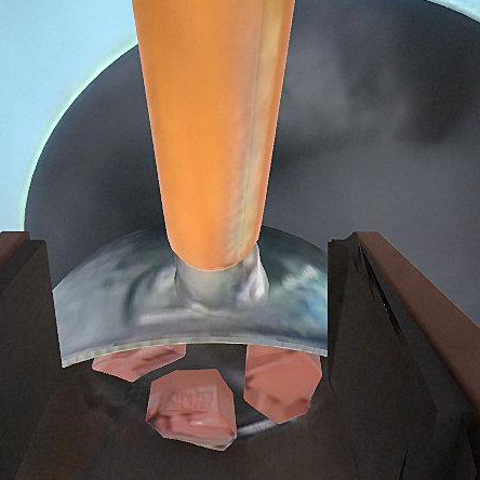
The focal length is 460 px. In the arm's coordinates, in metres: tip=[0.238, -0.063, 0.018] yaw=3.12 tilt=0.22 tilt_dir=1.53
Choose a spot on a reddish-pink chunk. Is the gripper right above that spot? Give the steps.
Reddish-pink chunk: pixel (196, 397)
Where the gripper would land: (196, 222)
Error right in the picture ≈ -0.006 m
Error up in the picture ≈ -0.155 m
Picture right, in the arm's axes = (cos(yaw), sin(yaw)) = (cos(3.12), sin(3.12)) = (-1.000, 0.022)
Picture up, in the arm's axes = (-sin(yaw), cos(yaw)) = (-0.022, -1.000)
Move = error right * picture right + error up * picture up = -0.006 * (-1.000, 0.022) + (-0.155) * (-0.022, -1.000) = (0.009, 0.155) m
Goal = tip + move = (0.238, -0.063) + (0.009, 0.155) = (0.247, 0.092) m
Length of the move = sqrt(0.009^2 + 0.155^2) = 0.155 m
Lined up (within 0.02 m)? 0.155 >= 0.02, so no
